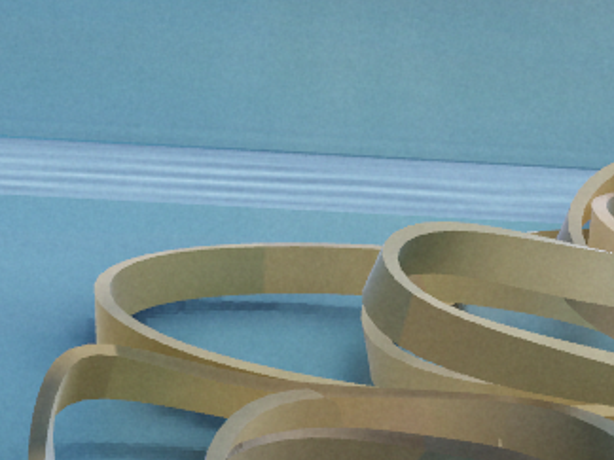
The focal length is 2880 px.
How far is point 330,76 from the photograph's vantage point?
1.888 feet

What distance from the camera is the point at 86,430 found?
350 mm

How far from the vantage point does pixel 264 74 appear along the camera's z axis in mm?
571

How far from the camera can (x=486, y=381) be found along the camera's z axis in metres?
0.34

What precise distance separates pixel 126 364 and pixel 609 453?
0.06m

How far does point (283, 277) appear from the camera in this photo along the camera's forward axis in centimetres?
40.4

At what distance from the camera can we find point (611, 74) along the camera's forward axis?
0.60m

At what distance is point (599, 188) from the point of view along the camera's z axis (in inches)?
16.69

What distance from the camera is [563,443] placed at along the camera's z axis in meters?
0.34

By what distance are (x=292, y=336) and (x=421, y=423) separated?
0.05m

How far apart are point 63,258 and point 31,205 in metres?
0.03

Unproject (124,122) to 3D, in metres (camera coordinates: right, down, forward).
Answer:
(-0.033, -0.020, 0.523)

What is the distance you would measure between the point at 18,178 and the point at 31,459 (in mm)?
152

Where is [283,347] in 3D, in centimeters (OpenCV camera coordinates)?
(-0.3, 1.6, 38.9)

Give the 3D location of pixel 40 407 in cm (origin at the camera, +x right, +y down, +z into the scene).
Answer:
(-3.0, 2.0, 32.3)

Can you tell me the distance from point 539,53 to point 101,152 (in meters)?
0.16

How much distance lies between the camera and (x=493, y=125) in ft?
1.80
